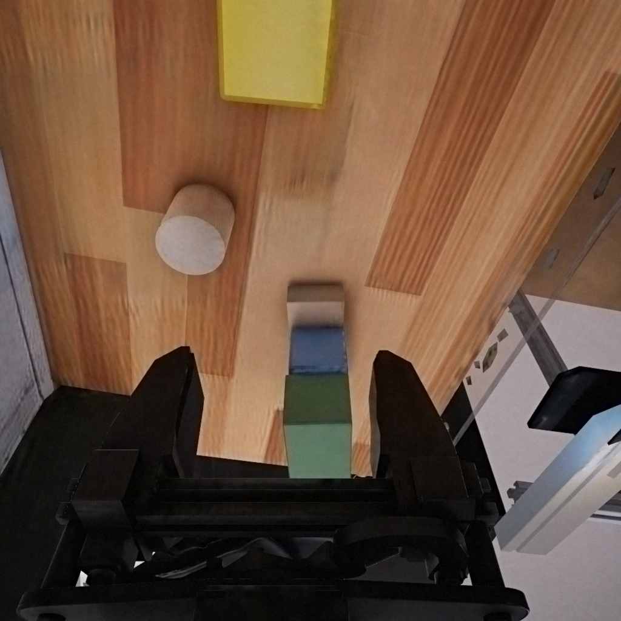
**Question:** Depth of the green arch block located at column 327, row 412 from the viewer?
**Answer:** 19.9 centimetres

**Question:** Tell me which of the cylinder located at column 196, row 236 and the natural wood plank located at column 308, row 313 is more distant from the lens.
**Answer:** the natural wood plank

**Question:** Depth estimate for the blue block located at column 306, row 352, please.
**Answer:** 22.4 centimetres

**Question:** What's the spatial distance between the natural wood plank located at column 308, row 313 and the cylinder located at column 196, row 236?
**Answer:** 7.1 centimetres

**Question:** Camera distance of the spot at pixel column 293, row 606?
**Answer:** 8.5 centimetres

**Question:** what depth is the spot at pixel column 275, row 256 at
**Answer:** 22.9 centimetres

**Question:** What depth does the camera see the spot at pixel column 381, row 400 at?
**Answer:** 12.3 centimetres

**Question:** Let me know whether the spot at pixel column 276, row 190 is farther from the camera than 40 centimetres.
**Answer:** no

